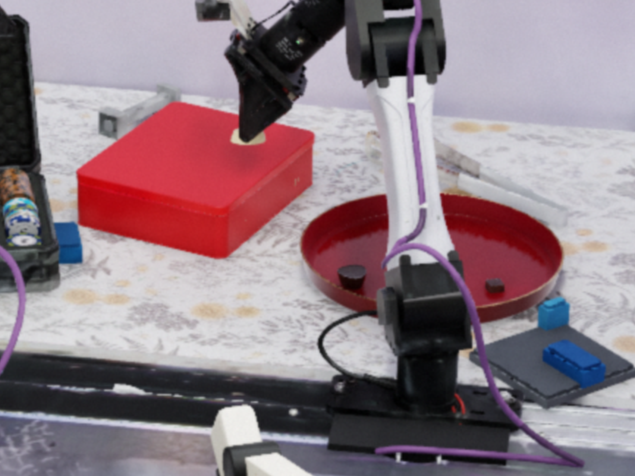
Question: How far does the grey bar at <110, 122> lie from the point of view of this shot in meters? Just the number.
Answer: 3.38

Question: Is the spot at <414, 302> set back farther from the camera than the red box lid at <198, 158>? Write 1 for yes and 0 for no.
Answer: 0

Question: Give me the depth of the spot at <493, 208>. I need it in meters. Just the number.
Answer: 3.19

